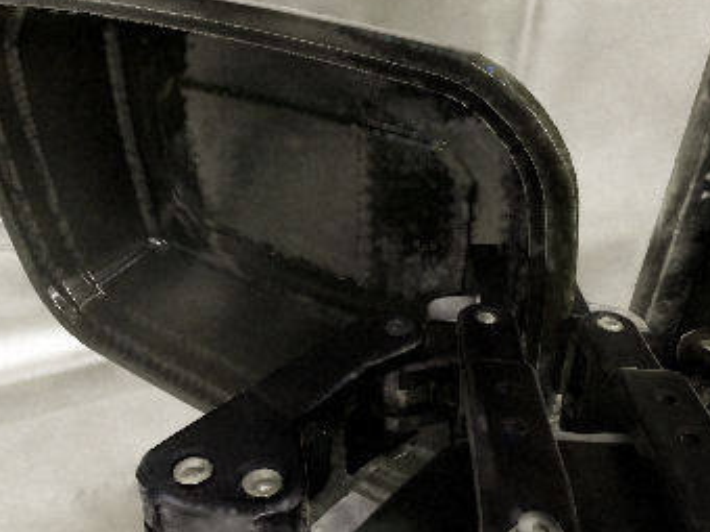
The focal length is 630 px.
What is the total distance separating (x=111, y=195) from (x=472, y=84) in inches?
8.16

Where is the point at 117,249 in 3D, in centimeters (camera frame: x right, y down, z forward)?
(-10.5, -0.8, 29.0)

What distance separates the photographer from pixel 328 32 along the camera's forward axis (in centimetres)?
13.1

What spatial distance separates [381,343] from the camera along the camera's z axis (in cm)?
11.7

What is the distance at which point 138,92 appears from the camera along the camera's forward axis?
260 millimetres

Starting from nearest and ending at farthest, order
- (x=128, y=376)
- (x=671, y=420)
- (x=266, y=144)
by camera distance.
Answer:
(x=671, y=420)
(x=266, y=144)
(x=128, y=376)

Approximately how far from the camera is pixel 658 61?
277 millimetres

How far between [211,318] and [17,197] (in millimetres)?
89

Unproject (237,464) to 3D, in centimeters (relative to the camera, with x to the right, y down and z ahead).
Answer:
(-1.6, 2.7, 8.8)

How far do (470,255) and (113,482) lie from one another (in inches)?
8.32

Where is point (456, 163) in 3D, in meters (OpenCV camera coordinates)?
(0.031, -0.031, 0.189)

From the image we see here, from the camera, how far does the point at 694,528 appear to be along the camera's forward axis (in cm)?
7.3

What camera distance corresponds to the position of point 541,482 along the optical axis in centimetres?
7.9

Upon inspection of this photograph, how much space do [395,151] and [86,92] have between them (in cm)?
13.6

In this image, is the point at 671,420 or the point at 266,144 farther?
the point at 266,144

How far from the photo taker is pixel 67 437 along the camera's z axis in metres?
0.31

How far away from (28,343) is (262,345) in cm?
15.2

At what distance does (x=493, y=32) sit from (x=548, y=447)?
318 mm

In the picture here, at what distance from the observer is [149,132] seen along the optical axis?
26.8 centimetres

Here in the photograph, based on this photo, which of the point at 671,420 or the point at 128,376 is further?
the point at 128,376

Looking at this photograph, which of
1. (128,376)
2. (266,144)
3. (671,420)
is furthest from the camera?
(128,376)

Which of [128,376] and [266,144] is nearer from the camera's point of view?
[266,144]

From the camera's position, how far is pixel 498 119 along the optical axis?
124 millimetres
